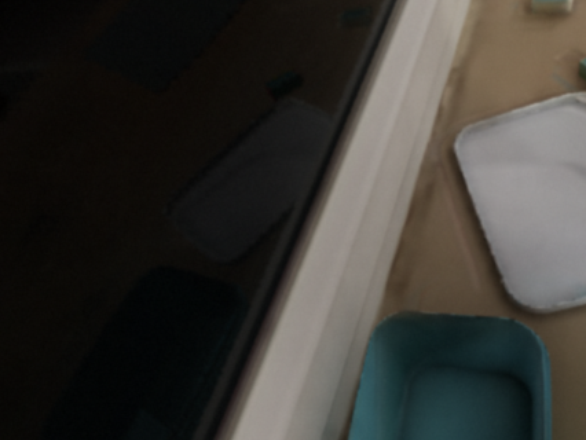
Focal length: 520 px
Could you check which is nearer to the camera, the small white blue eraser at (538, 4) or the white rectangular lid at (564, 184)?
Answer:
white rectangular lid
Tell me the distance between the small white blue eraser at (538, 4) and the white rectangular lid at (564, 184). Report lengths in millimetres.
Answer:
216
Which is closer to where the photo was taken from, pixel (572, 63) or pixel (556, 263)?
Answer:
pixel (556, 263)
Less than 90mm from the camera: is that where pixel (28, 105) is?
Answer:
No
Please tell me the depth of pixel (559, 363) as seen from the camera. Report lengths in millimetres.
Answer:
301
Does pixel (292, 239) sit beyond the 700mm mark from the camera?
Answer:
No
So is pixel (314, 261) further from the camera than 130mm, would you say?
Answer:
Yes
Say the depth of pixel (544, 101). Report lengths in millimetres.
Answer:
418
